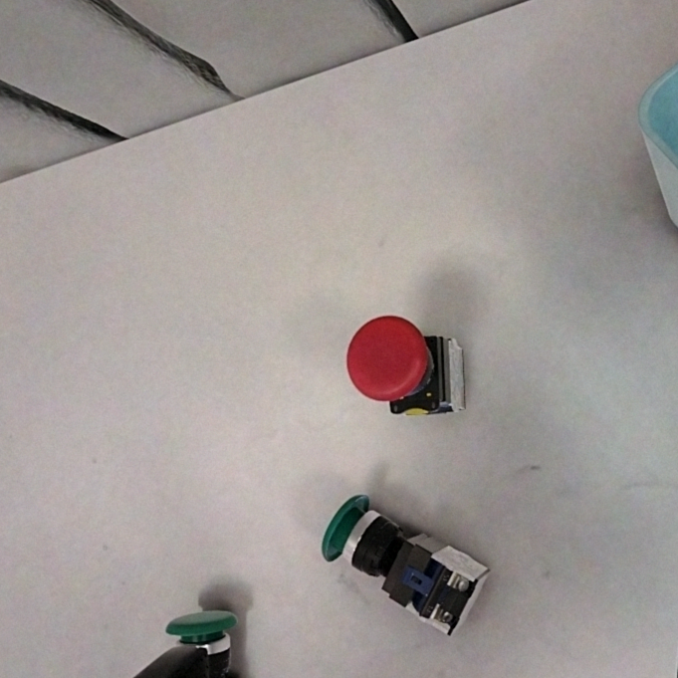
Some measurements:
Q: depth from camera for the green button at pixel 428,567
A rough figure will do. Tell me briefly.
A: Roughly 32 centimetres from the viewpoint.
Q: Is it more than 60 centimetres from the camera to the red button at pixel 383,361? Return a boolean.
A: False
Q: In three-dimensional space, how far apart are point 434,364 and point 221,667? A rough figure will do. Answer in a sentence.
A: I get 20 centimetres.
